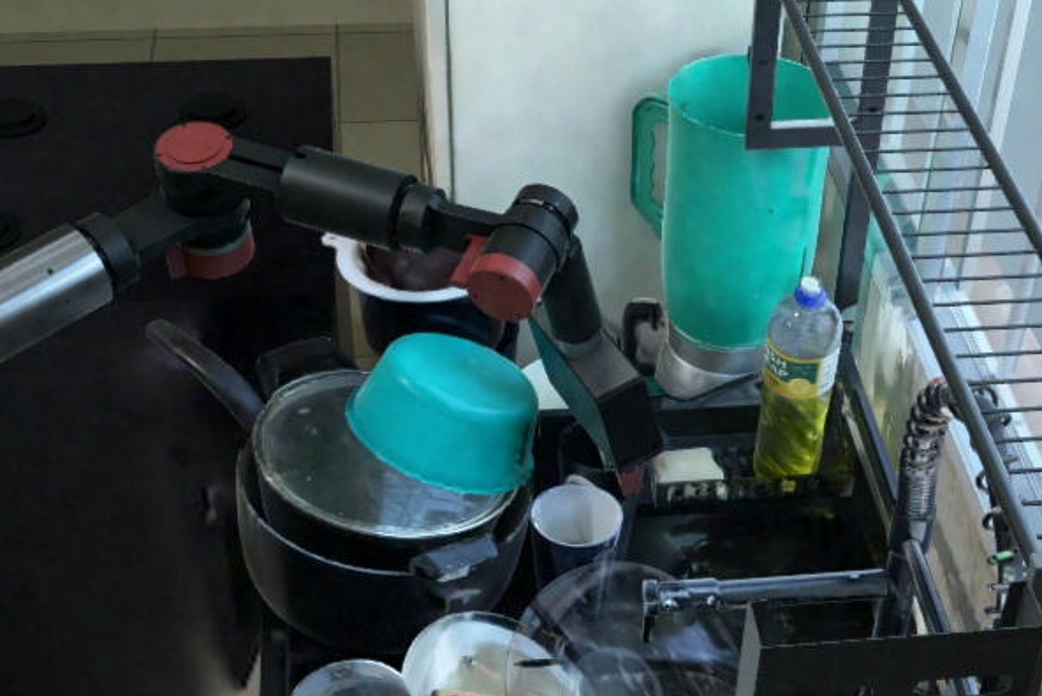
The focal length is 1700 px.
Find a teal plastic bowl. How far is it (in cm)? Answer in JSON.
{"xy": [447, 402], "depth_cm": 141.9}
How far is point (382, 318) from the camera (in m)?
1.54
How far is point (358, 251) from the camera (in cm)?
157.4
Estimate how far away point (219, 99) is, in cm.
219.5
